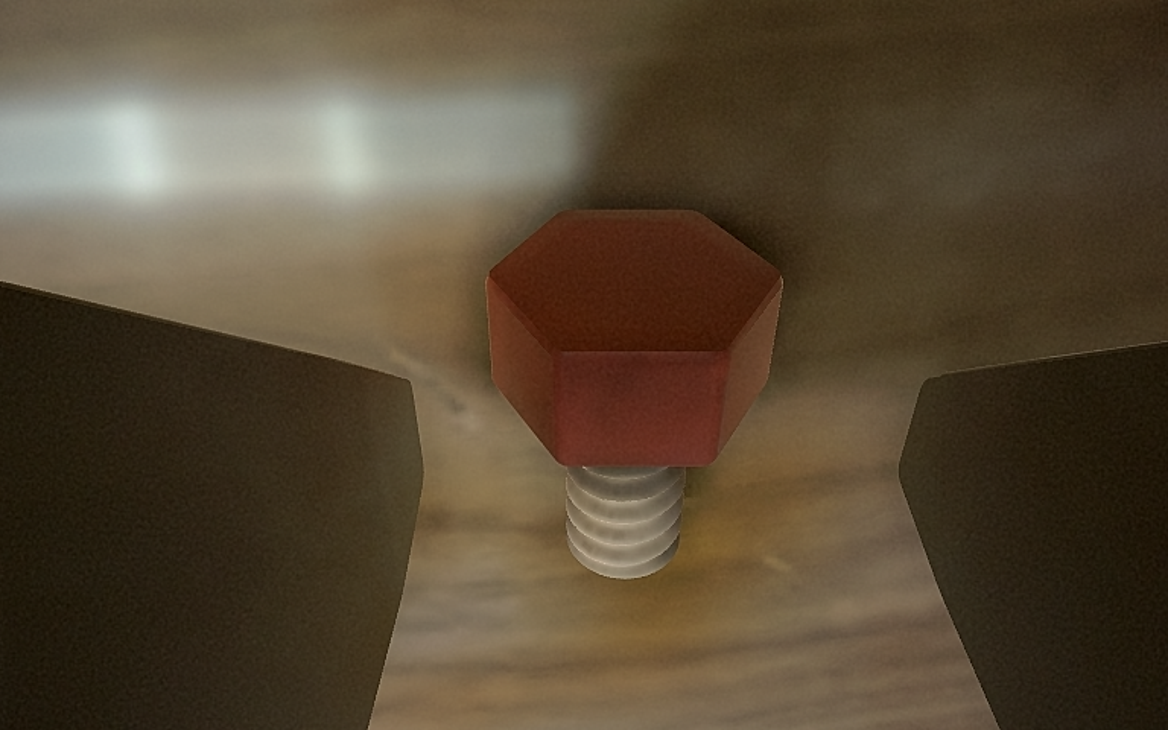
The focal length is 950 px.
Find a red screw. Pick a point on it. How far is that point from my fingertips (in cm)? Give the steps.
Where the fingertips would meet: pixel (663, 423), depth ≈ 8.5 cm
Red screw: pixel (580, 345), depth ≈ 7.1 cm
Forward = object depth - fingertip depth = 7.1 - 8.5 = -1.4 cm
Right of the fingertips ≈ -0.7 cm
Down from the fingertips ≈ -0.7 cm
Total distance = √(forward² + right² + down²) = √((-1.4)² + (-0.7)² + (-0.7)²) = 1.7 cm
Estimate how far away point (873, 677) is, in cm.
11.7
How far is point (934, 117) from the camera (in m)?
0.088
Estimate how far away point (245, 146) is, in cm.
8.8
